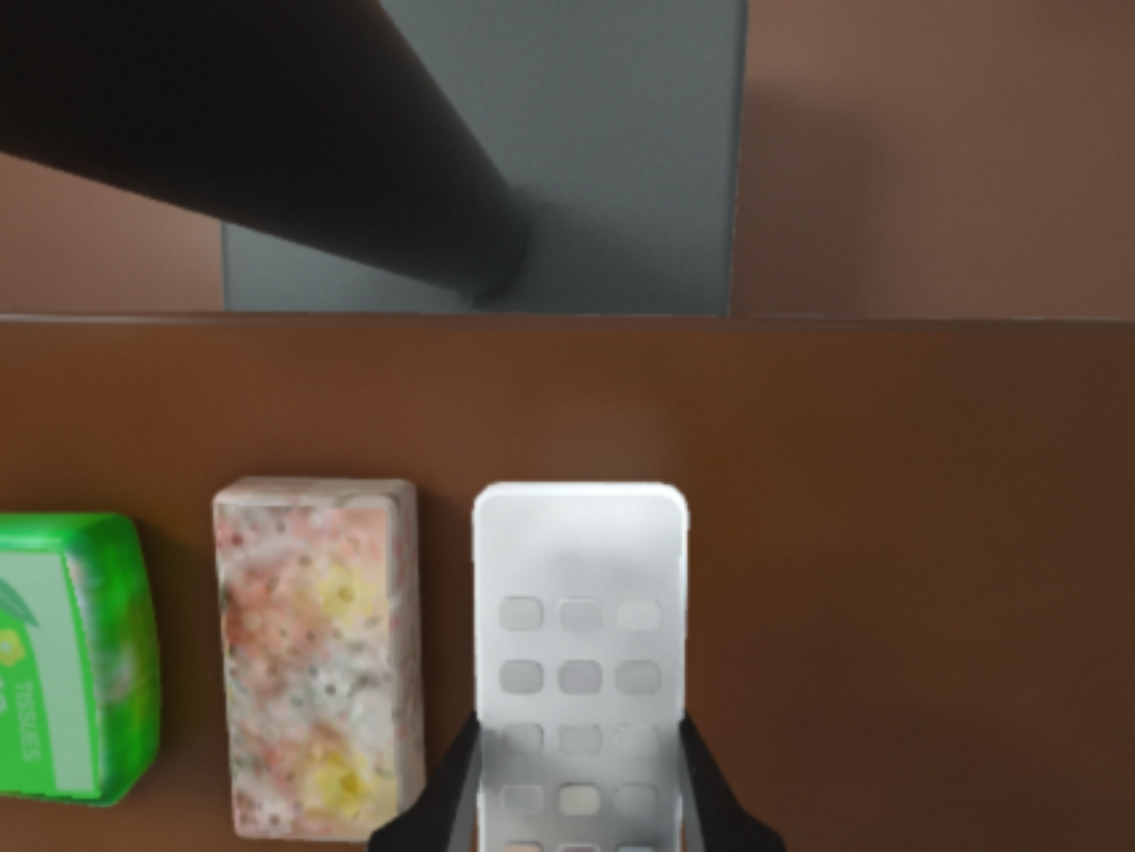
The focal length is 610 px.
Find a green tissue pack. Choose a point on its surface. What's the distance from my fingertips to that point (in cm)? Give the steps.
Where the fingertips would meet: pixel (580, 710), depth ~ 13.5 cm
Green tissue pack: pixel (30, 595), depth ~ 16.5 cm
Forward = object depth - fingertip depth = 16.5 - 13.5 = 3.0 cm
Right of the fingertips ~ -15.0 cm
Down from the fingertips ~ -1.7 cm
Straight-line distance = sqrt(forward**2 + right**2 + down**2) = sqrt(3.0**2 + (-15.0)**2 + (-1.7)**2) = 15.4 cm
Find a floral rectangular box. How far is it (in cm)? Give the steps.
Location: (289, 658)
Edge pixels: (314, 479), (325, 840)
Apparent size = sqrt((325 - 314)**2 + (840 - 479)**2) = 361 px
Physical size ~ 10.4 cm
Distance = focal length * physical size / apparent size = 610 * 10.4 / 361 = 17.6 cm
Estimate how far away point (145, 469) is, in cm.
18.1
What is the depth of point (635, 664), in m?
0.123
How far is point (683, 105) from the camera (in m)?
0.625
